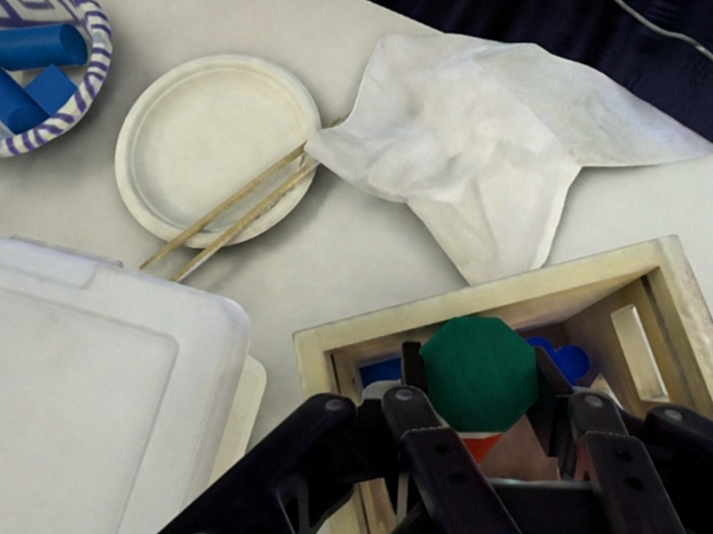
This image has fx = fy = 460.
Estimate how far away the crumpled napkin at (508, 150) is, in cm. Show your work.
Physical size ≈ 14.3 cm
Edge pixels: (441, 246), (571, 61)
Apparent size = √((571 - 441)² + (246 - 61)²) = 226 px
Distance = focal length × physical size / apparent size = 460 × 14.3 / 226 = 29.1 cm
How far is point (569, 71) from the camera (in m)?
0.29
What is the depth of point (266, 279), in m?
0.32
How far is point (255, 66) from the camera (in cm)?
34.0
